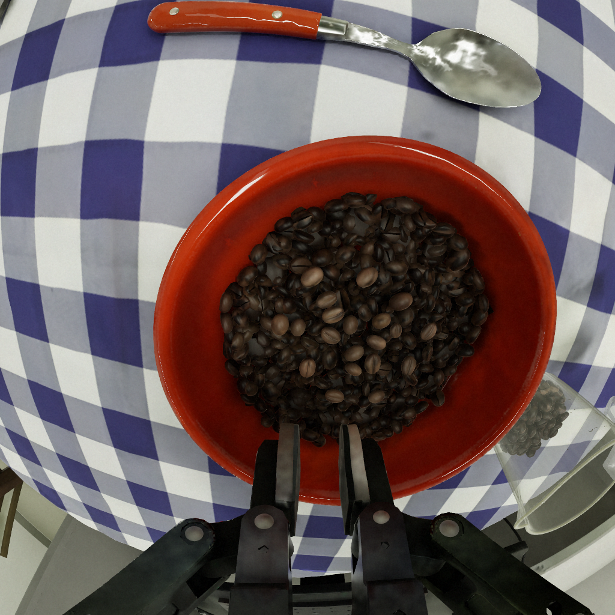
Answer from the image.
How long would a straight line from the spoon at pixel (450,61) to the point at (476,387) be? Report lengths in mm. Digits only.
166
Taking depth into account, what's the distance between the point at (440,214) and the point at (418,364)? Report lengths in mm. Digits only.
75
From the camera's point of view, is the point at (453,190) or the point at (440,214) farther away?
point at (440,214)
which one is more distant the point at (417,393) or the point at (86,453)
point at (86,453)
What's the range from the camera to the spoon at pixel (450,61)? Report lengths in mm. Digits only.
111
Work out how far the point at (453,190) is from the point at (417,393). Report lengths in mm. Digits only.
108
